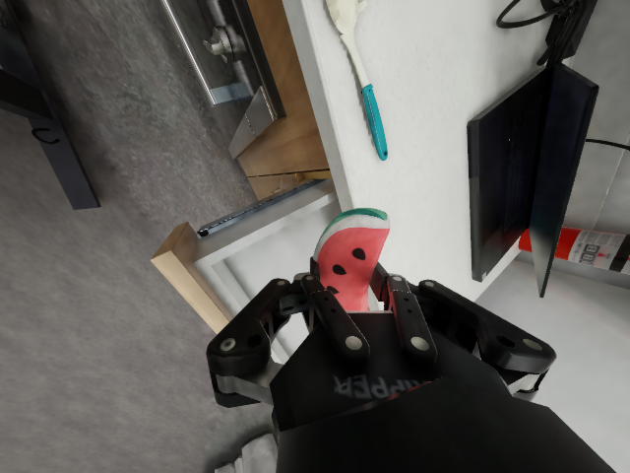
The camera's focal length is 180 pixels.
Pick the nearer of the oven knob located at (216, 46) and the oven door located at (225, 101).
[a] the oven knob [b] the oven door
[a]

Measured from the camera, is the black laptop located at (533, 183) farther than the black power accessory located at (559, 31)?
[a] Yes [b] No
[a]

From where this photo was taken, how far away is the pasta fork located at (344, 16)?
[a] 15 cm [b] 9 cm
[a]

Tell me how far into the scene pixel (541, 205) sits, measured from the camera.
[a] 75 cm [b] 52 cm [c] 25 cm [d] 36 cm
[d]

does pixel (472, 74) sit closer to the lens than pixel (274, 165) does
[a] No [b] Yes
[b]

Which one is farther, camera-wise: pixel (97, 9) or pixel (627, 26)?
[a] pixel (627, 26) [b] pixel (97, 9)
[b]

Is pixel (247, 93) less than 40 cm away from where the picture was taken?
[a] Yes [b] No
[a]

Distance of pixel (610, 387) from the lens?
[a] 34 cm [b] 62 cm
[a]

